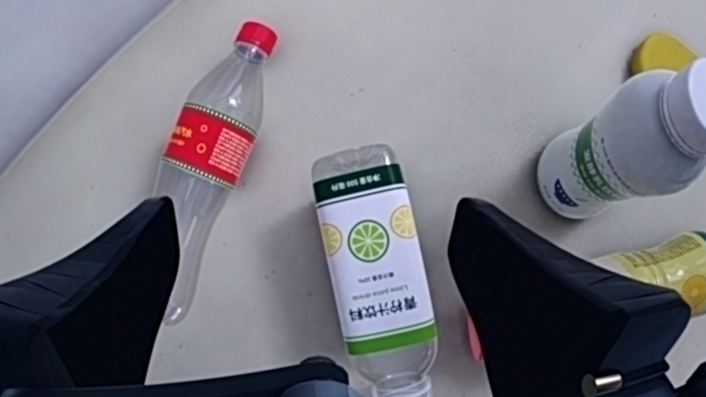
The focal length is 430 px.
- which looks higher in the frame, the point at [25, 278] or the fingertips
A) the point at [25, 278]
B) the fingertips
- B)
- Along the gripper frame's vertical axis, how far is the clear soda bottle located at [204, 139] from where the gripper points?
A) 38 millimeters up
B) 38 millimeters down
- B)
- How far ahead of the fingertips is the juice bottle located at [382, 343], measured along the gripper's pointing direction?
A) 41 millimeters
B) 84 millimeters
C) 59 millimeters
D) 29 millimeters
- C)
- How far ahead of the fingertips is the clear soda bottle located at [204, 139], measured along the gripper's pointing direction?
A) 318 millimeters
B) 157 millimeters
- B)
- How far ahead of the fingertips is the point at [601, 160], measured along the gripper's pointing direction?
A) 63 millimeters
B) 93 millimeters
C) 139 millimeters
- A)
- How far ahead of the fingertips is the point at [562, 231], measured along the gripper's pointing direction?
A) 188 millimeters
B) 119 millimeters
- B)
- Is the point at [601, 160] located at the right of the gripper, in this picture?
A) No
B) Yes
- B)
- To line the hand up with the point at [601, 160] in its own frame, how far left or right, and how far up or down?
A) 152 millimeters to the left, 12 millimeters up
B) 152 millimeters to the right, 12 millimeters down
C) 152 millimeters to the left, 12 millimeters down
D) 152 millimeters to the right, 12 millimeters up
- B)
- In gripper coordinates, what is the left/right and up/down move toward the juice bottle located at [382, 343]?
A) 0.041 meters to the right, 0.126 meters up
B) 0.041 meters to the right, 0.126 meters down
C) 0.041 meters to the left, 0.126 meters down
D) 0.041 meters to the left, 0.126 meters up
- B)
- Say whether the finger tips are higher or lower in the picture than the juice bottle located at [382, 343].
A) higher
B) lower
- A)
